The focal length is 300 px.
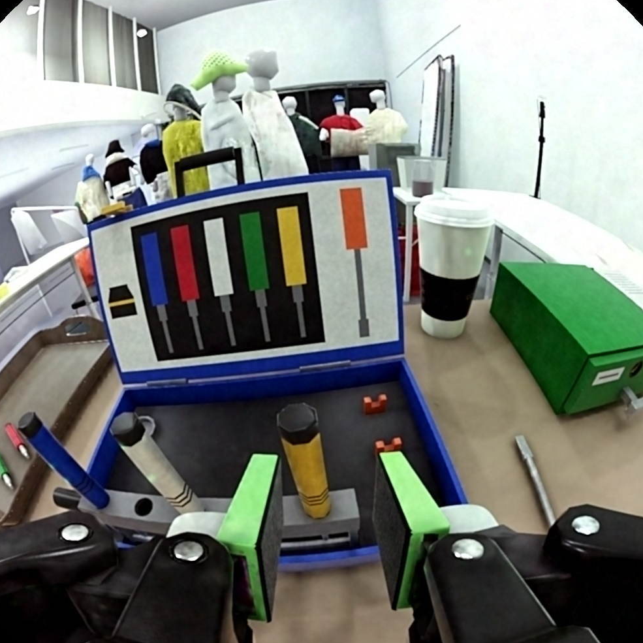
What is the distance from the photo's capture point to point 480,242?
0.948ft

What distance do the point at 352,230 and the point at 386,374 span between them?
0.482ft

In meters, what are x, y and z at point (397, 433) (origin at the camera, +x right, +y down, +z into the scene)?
(0.068, 0.101, 0.252)

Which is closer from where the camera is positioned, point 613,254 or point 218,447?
point 218,447

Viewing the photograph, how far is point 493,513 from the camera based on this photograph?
0.178 meters

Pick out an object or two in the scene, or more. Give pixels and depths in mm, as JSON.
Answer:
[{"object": "green box", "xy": [569, 318], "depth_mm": 241}, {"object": "white screwdriver", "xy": [132, 434], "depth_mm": 91}, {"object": "yellow screwdriver", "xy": [314, 491], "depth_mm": 111}, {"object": "white coffee cup", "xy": [444, 295], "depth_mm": 333}, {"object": "blue screwdriver", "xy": [38, 437], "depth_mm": 92}]

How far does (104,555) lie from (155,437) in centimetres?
28.8

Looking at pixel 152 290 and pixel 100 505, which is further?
pixel 152 290

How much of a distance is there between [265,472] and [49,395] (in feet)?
1.577

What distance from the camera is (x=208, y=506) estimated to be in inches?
5.28

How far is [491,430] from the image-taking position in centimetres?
24.6

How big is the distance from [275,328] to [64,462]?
8.21 inches

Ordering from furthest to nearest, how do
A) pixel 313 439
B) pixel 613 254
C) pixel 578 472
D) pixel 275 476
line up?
pixel 613 254
pixel 578 472
pixel 313 439
pixel 275 476

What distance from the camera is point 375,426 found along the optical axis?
0.262 m

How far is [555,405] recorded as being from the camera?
0.241 meters

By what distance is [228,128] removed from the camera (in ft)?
4.497

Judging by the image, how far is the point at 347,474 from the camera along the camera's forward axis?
0.731 ft

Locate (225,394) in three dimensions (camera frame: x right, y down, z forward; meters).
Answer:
(-0.100, 0.076, 0.296)
